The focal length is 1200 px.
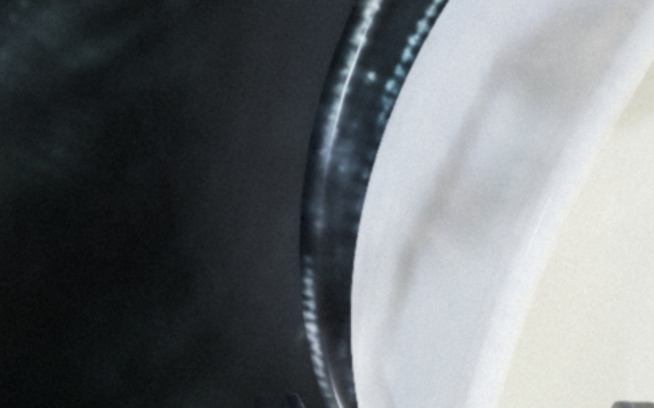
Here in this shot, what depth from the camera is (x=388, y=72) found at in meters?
0.235

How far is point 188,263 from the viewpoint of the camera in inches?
9.56

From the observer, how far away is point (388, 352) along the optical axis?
0.177 meters

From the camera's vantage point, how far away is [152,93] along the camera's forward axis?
0.233 m

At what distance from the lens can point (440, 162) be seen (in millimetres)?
171

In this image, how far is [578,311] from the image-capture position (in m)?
0.243

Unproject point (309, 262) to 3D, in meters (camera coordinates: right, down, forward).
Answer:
(-0.004, 0.012, 0.245)

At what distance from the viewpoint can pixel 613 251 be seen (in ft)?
0.793

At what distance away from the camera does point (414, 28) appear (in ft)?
0.768

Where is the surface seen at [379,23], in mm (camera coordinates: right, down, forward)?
(10, -35, 234)

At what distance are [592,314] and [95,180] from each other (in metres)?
0.103

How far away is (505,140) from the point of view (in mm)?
144

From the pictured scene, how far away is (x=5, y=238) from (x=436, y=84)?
9.3cm

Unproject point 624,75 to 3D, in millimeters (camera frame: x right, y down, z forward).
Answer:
(29, -13, 122)

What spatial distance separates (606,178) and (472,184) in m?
0.095
